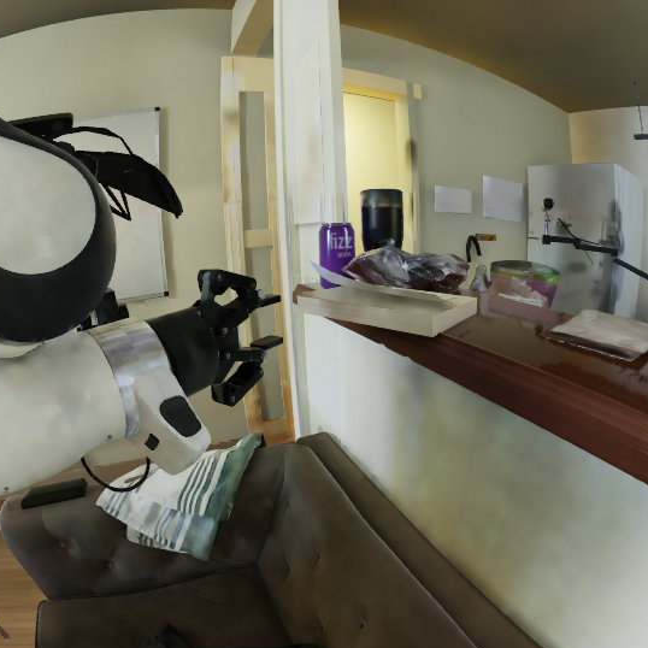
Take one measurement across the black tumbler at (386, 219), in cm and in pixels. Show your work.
True span ≈ 8.4 cm
Opposite edges: (360, 219), (403, 219)
Span in pixels = 403 - 360 = 43 px
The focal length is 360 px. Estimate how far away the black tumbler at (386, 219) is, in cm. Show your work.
Depth = focal length * true span / span in pixels = 360 * 8.4 / 43 = 70.3 cm
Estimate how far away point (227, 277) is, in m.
0.324
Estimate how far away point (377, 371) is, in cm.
62.5
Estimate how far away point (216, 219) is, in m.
1.566
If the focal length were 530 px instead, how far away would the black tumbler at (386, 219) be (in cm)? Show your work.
Depth = focal length * true span / span in pixels = 530 * 8.4 / 43 = 103.5 cm
